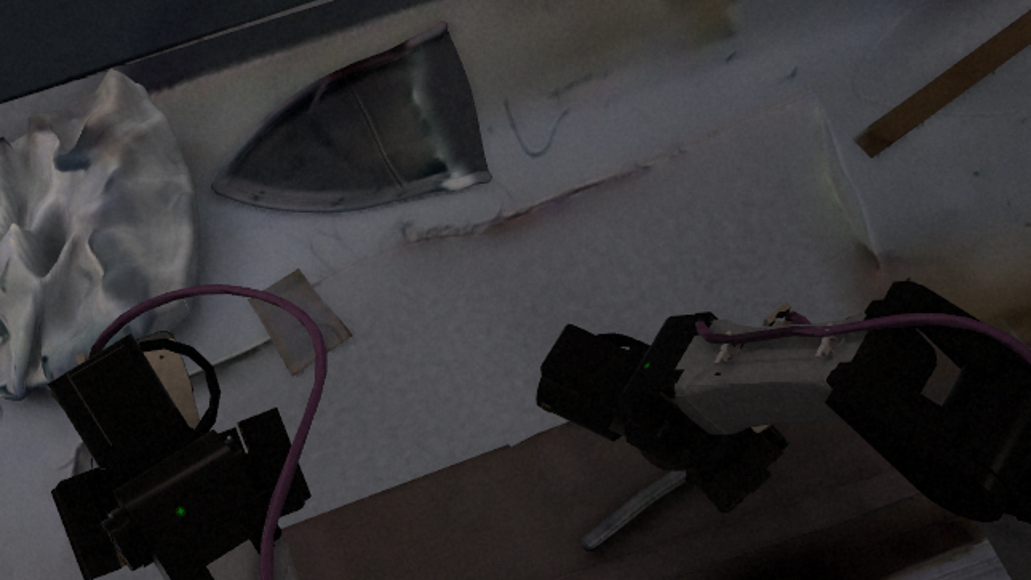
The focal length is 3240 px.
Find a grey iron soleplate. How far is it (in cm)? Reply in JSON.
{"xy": [387, 120], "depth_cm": 252.9}
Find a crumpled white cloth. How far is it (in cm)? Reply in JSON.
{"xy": [75, 230], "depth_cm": 245.1}
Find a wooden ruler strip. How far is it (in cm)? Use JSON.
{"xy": [967, 75], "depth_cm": 249.0}
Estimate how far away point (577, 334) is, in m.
2.19
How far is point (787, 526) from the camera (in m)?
2.33
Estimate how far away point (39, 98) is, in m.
2.58
